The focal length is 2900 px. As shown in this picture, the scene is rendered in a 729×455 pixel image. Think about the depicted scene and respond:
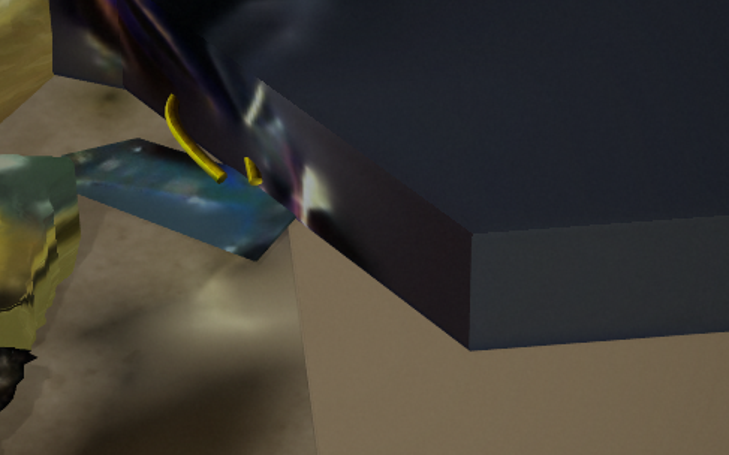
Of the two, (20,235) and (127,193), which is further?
(127,193)

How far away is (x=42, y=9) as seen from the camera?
1.167m

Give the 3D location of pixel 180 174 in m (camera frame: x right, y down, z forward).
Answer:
(-0.072, -0.021, 1.142)

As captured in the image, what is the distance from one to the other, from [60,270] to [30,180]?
0.045 m

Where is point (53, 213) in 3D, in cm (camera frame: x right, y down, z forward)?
(-11.4, -0.5, 106.4)

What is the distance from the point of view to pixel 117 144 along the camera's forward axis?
3.788 ft

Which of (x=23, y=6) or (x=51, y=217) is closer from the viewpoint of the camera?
(x=51, y=217)

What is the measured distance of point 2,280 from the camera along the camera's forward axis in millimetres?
1043

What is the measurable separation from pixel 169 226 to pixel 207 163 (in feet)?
0.099

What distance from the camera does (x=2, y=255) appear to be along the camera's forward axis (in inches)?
41.26

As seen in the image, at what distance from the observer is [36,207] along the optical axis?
1060 mm

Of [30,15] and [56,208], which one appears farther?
[30,15]

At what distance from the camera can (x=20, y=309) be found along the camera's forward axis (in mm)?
1043

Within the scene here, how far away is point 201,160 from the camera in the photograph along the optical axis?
1.130 m

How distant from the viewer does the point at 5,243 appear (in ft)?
3.445

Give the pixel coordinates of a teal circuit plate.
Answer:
(216,208)

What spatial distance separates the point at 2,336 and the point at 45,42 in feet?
0.562

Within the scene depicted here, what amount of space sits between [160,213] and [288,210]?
0.162 feet
